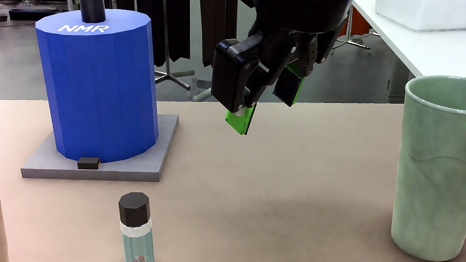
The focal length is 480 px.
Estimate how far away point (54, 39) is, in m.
0.529
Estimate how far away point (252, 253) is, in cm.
46.7
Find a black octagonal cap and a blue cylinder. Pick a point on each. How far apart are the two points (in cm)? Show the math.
Black octagonal cap: pixel (136, 210), depth ≈ 40.3 cm
Blue cylinder: pixel (73, 50), depth ≈ 52.9 cm
Offset across the image ≈ 18.3 cm
Depth offset = 52.9 - 40.3 = 12.6 cm
Total distance = √(offset across the image² + depth offset²) = √(18.3² + 12.6²) = 22.2 cm
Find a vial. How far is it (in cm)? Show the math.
Location: (142, 238)
Opposite edges: (122, 241), (152, 238)
Size in the image = √((152 - 122)² + (241 - 238)²) = 30 px
Actual size ≈ 2.7 cm
Depth = focal length × actual size / size in the image = 480 × 2.7 / 30 = 43.2 cm
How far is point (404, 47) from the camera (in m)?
1.097
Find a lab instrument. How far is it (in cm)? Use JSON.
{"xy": [149, 170], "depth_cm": 57.8}
